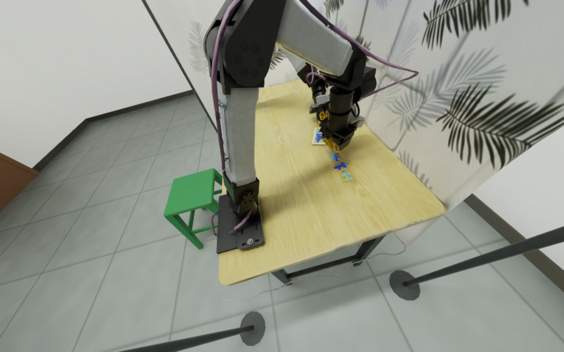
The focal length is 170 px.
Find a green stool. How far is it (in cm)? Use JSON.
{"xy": [200, 194], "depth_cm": 95.9}
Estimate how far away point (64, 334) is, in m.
1.029
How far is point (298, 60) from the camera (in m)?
0.612
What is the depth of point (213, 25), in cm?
23.5
